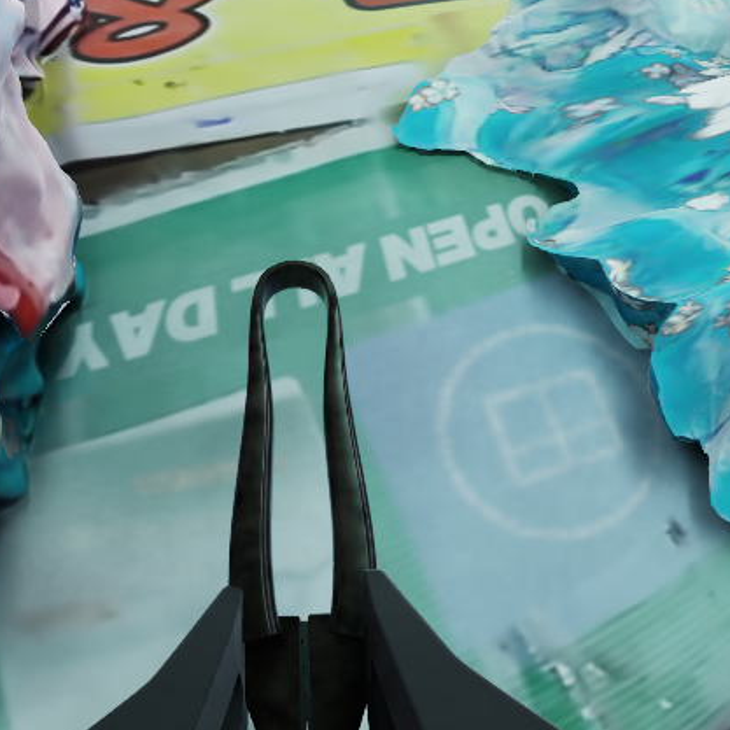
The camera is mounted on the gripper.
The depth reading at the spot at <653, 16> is 241 mm.
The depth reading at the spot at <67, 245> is 196 mm.
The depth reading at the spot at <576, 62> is 263 mm.
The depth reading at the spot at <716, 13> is 234 mm.
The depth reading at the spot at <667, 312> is 202 mm.
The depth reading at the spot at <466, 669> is 70 mm.
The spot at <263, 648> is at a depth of 102 mm.
